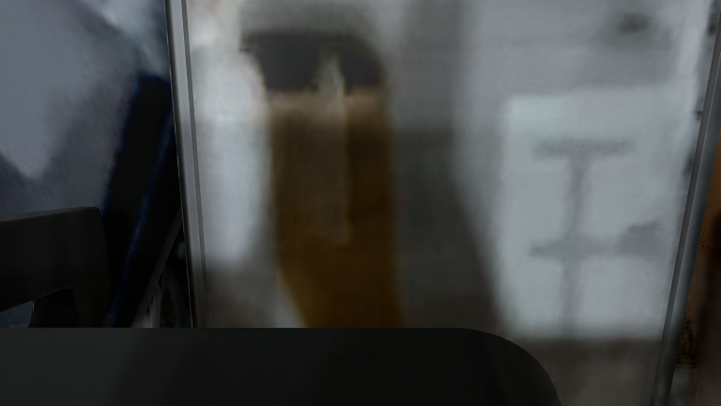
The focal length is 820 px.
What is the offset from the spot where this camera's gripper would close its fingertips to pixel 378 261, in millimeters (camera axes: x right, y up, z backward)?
(-7, -2, -1)

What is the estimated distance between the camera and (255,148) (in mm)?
116

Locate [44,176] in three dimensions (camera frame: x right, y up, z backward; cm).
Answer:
(-5.4, 0.5, -14.2)

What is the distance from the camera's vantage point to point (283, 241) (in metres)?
0.12

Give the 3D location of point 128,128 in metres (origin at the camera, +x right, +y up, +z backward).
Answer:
(-0.037, 0.012, -0.133)

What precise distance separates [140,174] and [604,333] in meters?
0.08

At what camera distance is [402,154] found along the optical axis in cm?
11.7

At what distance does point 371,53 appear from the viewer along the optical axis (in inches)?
4.36

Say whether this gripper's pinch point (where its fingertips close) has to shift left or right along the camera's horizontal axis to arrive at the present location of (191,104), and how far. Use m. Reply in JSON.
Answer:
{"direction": "left", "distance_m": 0.033}

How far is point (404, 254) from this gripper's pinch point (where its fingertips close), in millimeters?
3

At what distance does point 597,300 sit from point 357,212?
0.04 m

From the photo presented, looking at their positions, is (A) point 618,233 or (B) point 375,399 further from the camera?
(A) point 618,233

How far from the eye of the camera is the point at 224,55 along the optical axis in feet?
0.36

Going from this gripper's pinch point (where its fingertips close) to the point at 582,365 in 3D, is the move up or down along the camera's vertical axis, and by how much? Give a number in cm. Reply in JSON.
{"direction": "down", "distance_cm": 1.9}

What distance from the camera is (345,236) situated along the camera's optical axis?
0.12 metres

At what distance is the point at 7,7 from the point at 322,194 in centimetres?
6.0

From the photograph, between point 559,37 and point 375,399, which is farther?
point 559,37

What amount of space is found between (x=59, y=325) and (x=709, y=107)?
93 millimetres

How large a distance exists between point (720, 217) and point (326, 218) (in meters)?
0.06

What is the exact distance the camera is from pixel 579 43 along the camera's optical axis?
11.1 cm

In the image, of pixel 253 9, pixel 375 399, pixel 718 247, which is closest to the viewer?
pixel 375 399

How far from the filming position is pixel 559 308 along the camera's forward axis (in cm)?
12.7

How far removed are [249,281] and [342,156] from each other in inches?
0.96

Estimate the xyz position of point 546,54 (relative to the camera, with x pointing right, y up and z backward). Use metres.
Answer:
(0.025, 0.020, -0.111)

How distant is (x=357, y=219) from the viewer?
0.12m

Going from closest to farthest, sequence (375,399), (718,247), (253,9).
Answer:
(375,399) < (253,9) < (718,247)

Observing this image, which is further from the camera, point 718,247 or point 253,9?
point 718,247
